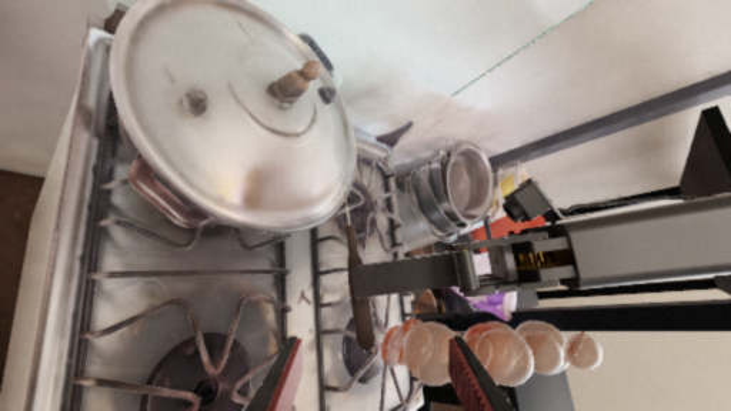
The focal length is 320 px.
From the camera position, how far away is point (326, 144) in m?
0.344

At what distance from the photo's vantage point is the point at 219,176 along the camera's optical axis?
259 mm

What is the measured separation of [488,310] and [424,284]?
78.0cm

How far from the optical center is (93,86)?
1.069ft

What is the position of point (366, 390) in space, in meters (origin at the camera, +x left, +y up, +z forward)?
(-0.001, -0.291, 0.501)

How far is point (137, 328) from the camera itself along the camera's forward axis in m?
0.309

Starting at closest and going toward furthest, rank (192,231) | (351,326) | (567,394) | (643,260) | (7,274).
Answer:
(643,260), (192,231), (351,326), (7,274), (567,394)

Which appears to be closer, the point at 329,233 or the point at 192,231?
the point at 192,231

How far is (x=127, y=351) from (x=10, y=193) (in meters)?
1.012

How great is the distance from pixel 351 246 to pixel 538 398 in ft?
4.920

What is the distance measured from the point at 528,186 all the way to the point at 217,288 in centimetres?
34.4

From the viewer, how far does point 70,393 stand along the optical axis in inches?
10.45

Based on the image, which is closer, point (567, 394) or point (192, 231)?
point (192, 231)

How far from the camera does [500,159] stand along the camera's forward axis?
993 mm

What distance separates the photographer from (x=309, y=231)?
0.497 metres

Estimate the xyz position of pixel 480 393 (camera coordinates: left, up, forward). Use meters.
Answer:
(-0.049, -0.081, 0.137)

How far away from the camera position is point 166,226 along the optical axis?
1.149 ft
